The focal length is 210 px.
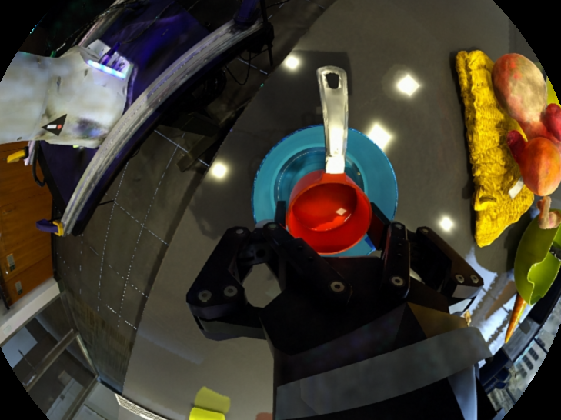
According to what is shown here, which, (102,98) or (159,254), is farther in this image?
(159,254)

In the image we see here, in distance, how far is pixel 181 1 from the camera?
0.696 ft

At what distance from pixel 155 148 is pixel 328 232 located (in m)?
1.269

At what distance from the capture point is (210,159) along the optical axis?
1097 millimetres

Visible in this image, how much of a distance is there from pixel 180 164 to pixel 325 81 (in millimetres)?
1067

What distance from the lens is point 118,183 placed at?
1143 millimetres

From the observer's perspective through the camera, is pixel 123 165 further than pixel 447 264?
Yes

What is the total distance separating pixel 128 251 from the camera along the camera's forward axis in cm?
127.5

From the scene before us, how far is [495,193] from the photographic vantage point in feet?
0.509

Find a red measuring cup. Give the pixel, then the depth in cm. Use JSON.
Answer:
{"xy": [345, 222], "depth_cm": 18.1}

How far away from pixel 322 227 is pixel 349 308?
11.9cm

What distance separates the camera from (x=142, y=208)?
1181 millimetres

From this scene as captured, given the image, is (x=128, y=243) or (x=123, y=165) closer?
(x=123, y=165)

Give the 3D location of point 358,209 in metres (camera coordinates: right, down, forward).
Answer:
(0.065, -0.001, 0.166)

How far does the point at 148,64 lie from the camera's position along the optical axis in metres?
0.228

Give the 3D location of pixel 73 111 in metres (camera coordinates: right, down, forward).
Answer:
(-0.259, -0.127, 0.151)

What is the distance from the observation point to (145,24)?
0.205 metres

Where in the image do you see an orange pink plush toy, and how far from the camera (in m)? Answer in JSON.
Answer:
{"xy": [512, 194], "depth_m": 0.135}
